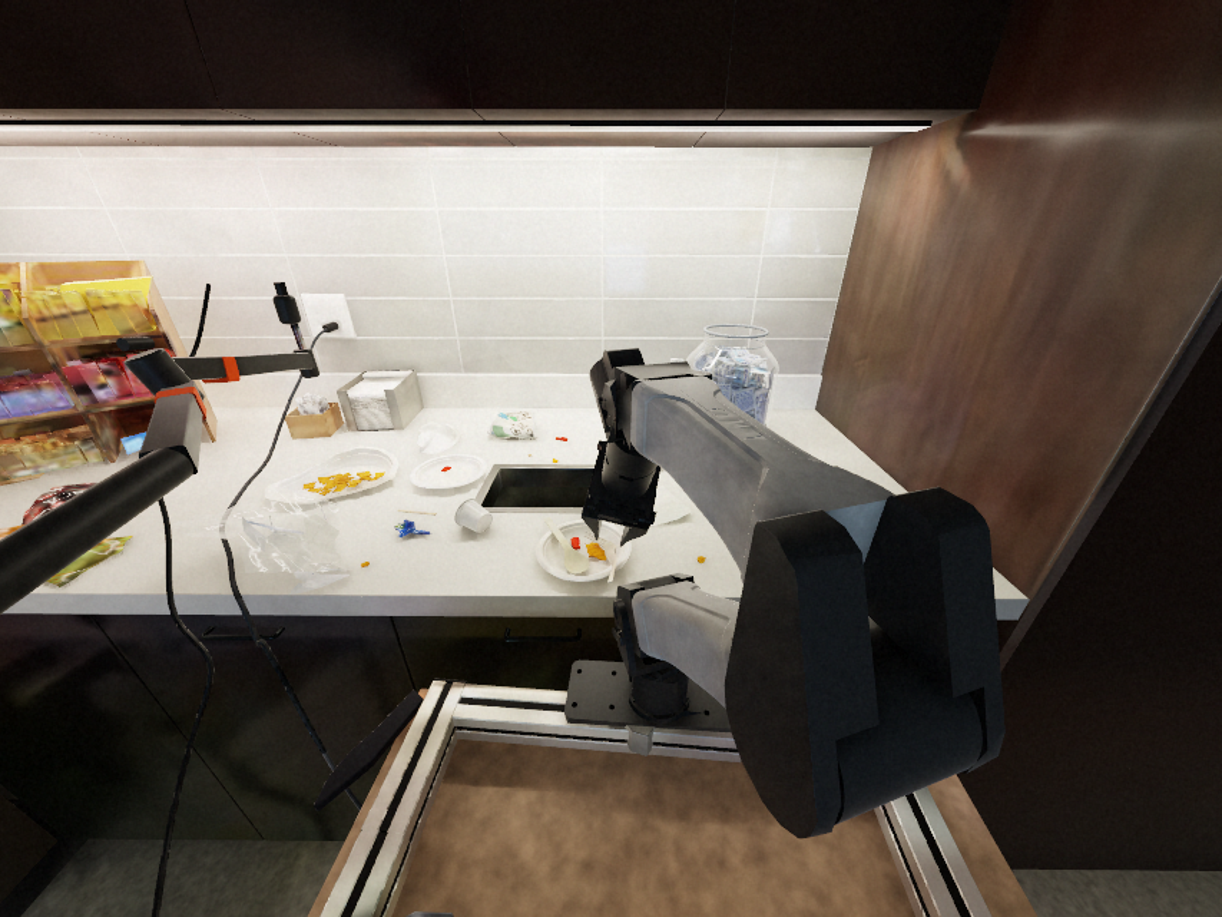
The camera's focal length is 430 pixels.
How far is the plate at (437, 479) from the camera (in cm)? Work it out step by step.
Real size ≈ 15.3 cm
Edge pixels: (412, 471), (487, 471)
Apparent size = 487 − 412 = 75 px
Depth = focal length × real size / apparent size = 430 × 15.3 / 75 = 87.7 cm
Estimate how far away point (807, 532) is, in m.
0.155
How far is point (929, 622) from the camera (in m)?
0.169
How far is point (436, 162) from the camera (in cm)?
100.6
